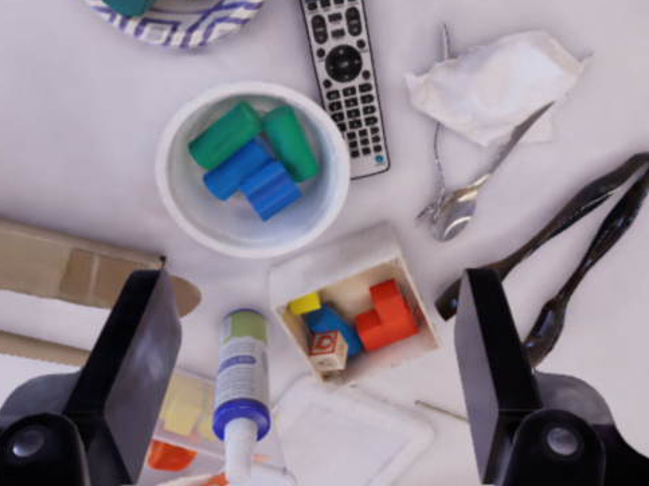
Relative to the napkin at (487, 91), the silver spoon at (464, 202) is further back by 9.5 cm.
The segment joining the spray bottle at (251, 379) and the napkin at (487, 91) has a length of 32.3 cm.
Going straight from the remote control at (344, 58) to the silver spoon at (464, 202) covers 19.4 cm.
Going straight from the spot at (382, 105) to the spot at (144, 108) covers 20.5 cm.
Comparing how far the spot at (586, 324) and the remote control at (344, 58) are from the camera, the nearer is the remote control at (344, 58).
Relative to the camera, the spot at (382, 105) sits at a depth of 51.0 cm.
